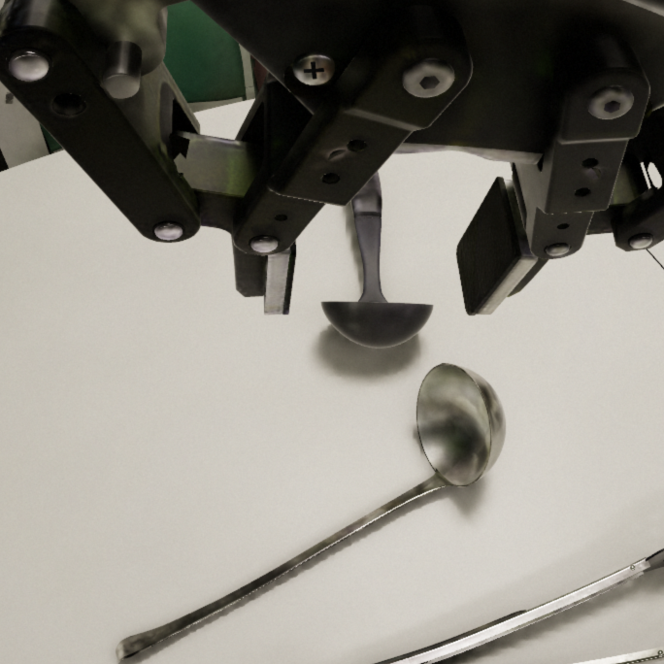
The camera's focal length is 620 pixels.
### The black ladle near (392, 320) is on the left or the right of the end effector?
right

### how far left or right do the fingers have to go to be in line with the utensil near (467, 428)
Use cm. Roughly is fine.
13 cm to the right

### Before approaching the surface at (488, 628), how far must I move horizontally and vertically to be lined up? Use cm. Roughly is fine.
12 cm to the right, 12 cm down

